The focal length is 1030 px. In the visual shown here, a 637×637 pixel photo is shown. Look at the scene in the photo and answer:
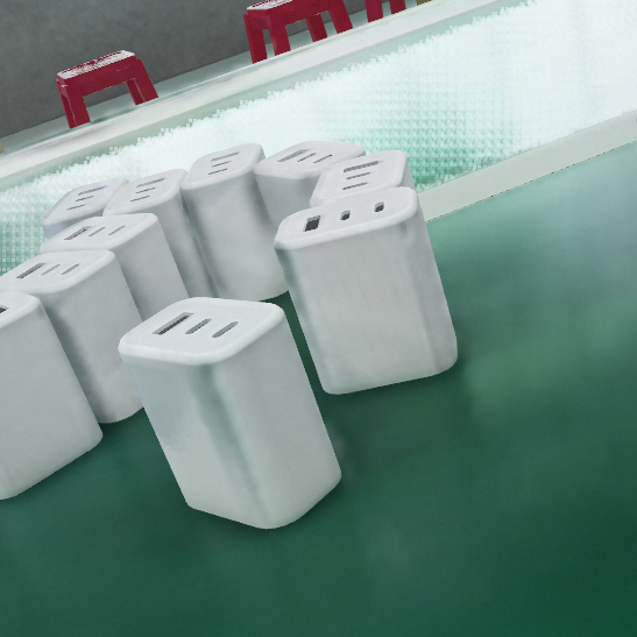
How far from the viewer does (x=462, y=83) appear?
65.3 centimetres

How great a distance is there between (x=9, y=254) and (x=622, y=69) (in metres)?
0.355

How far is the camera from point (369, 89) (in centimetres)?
71.6

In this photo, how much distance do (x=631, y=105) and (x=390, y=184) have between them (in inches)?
9.27

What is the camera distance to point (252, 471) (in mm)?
254

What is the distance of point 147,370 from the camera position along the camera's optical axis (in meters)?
0.260

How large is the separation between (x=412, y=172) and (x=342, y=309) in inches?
8.77

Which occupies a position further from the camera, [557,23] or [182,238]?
[557,23]

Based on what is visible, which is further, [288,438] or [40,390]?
[40,390]

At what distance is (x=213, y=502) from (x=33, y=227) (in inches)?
15.99

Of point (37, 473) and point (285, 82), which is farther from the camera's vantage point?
point (285, 82)

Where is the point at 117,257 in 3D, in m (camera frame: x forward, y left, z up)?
(0.356, 0.069, 0.020)

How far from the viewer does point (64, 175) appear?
2.462 feet

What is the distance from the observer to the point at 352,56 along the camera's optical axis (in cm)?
84.3

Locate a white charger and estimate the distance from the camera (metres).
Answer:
[193, 391], 0.250 metres

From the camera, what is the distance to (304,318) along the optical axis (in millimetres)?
311

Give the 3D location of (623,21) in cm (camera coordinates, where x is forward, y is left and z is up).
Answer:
(67.9, -19.4, 18.7)

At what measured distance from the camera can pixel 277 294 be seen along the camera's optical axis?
40.9 cm
